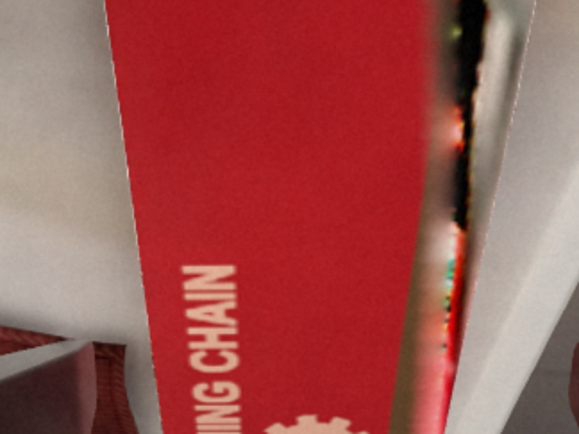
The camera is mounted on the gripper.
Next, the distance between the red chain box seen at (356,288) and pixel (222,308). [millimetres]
24 mm
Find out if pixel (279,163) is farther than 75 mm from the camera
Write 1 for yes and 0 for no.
1
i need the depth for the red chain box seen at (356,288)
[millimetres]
About 175 mm.
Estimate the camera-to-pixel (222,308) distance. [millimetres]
About 178 mm from the camera.
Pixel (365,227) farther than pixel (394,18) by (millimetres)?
26 mm.
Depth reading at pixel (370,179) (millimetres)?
That's 158 mm.
